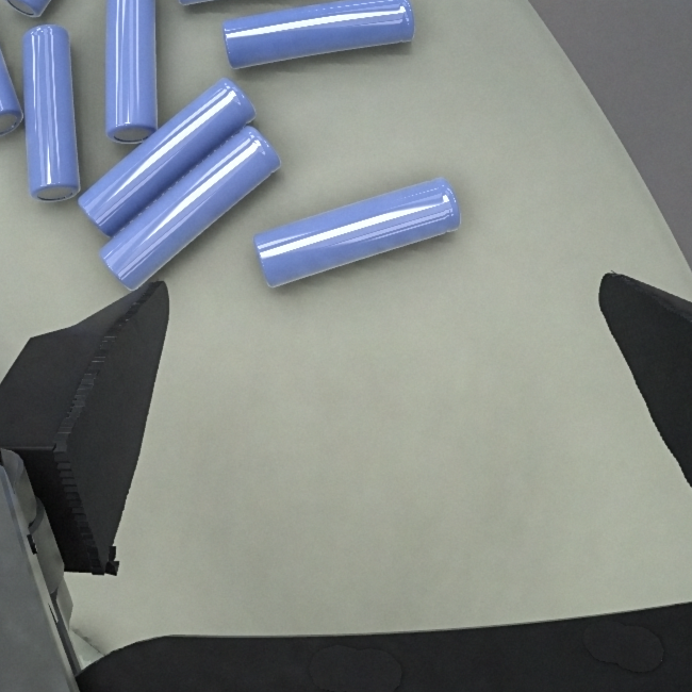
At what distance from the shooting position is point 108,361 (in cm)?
8.8

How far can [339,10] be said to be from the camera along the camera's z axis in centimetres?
22.1

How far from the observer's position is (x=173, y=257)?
0.22 meters

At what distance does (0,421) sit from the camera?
0.07m

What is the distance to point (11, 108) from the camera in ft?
0.72

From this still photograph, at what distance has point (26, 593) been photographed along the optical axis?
0.140 feet

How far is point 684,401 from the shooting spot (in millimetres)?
98

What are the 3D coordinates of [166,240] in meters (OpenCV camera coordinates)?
(-0.056, -0.034, 0.216)

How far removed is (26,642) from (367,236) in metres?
0.19

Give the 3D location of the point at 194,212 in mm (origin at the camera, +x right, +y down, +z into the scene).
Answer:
(-47, -42, 216)

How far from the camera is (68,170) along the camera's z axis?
0.718 ft
